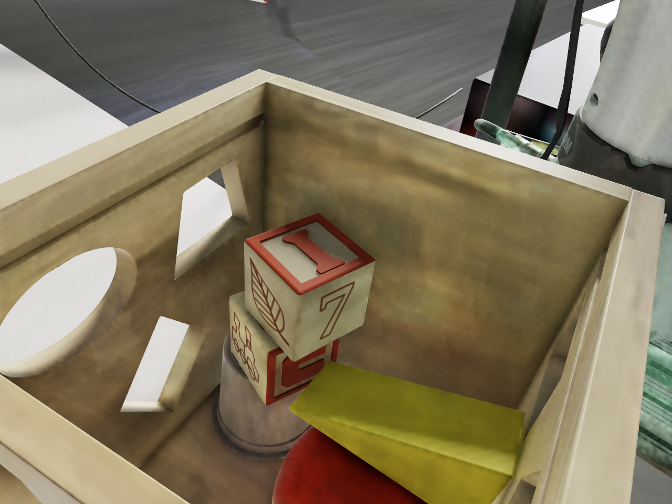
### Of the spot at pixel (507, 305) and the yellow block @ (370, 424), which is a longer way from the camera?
the spot at pixel (507, 305)

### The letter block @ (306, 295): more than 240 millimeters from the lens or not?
no

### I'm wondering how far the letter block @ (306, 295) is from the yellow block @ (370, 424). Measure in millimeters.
41 millimeters

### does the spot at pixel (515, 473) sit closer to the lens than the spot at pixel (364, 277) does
yes

